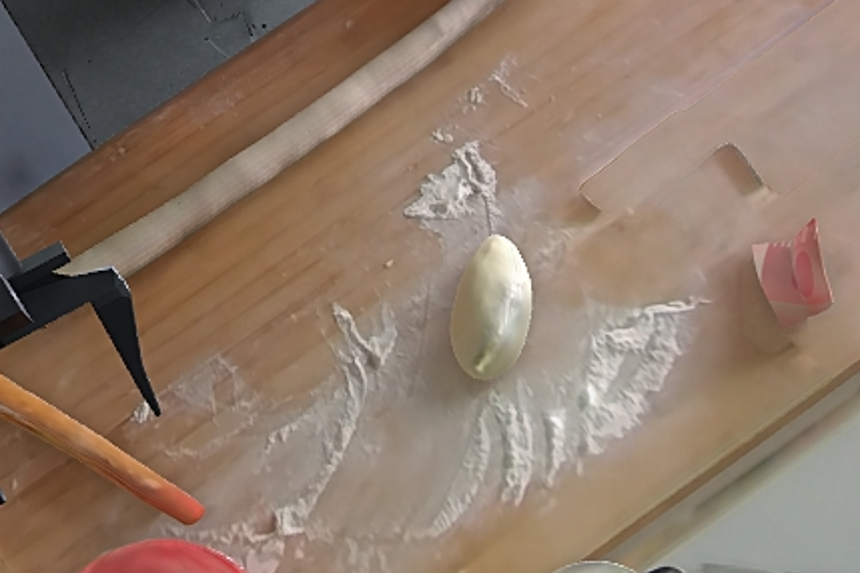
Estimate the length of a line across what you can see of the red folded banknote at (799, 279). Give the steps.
True size ≈ 6.1 cm
Edge pixels: (783, 242), (815, 314)
Apparent size = √((815 - 783)² + (314 - 242)²) = 79 px
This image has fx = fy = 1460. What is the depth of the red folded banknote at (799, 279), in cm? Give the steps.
Depth = focal length × true size / apparent size = 1460 × 6.1 / 79 = 112.7 cm
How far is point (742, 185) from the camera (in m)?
1.104
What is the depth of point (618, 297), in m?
1.089
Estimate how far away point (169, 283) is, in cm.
111.1
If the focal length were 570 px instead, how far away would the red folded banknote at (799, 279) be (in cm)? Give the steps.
Depth = focal length × true size / apparent size = 570 × 6.1 / 79 = 44.0 cm
